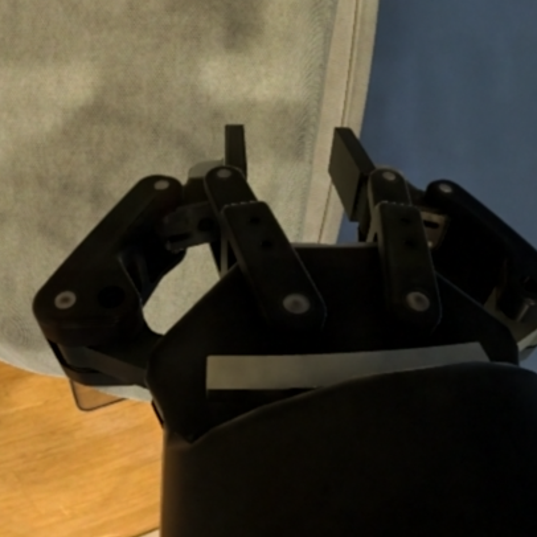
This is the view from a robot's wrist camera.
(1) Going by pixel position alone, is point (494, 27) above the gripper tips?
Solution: yes
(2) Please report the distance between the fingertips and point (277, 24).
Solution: 80 mm
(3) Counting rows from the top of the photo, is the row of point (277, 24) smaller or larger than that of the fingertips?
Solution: smaller
